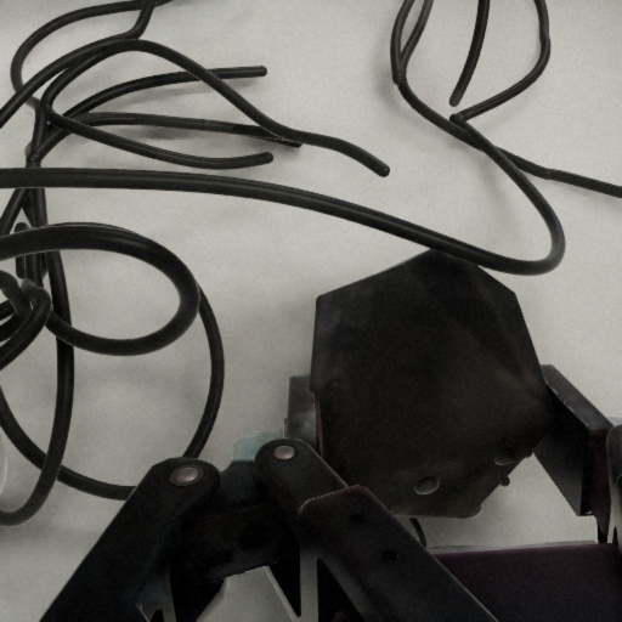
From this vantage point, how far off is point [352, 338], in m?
0.150

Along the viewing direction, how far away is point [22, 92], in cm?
21.0

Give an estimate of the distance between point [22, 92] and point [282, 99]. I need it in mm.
93

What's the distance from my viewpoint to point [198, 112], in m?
0.240

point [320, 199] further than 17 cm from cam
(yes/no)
no

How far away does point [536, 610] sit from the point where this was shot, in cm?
8.3

